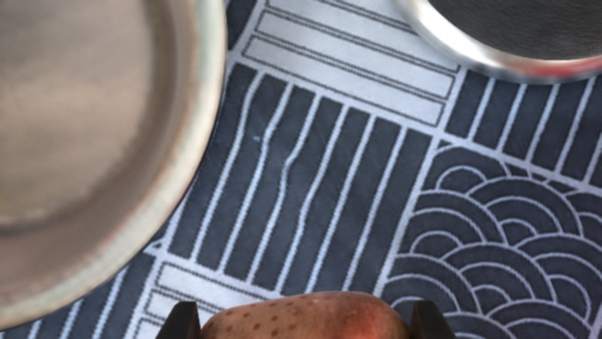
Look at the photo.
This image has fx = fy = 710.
the point at column 374, row 103 further from lens than the point at column 200, row 5
1: Yes
2: No
1
From this vantage point, how far off is the point at column 51, row 201?
1: 252 millimeters
2: 412 millimeters
3: 672 millimeters
1
If I'm looking through this camera, how far away is the point at column 1, row 238?
1: 249 millimeters
2: 127 millimeters
1
Distance of the point at column 97, row 225 from camera < 400 millimeters?
1: No
2: Yes
2
Any idea how far the point at column 200, row 5 is from the point at column 374, row 103?
1: 125 millimeters
2: 46 millimeters
3: 76 millimeters
3
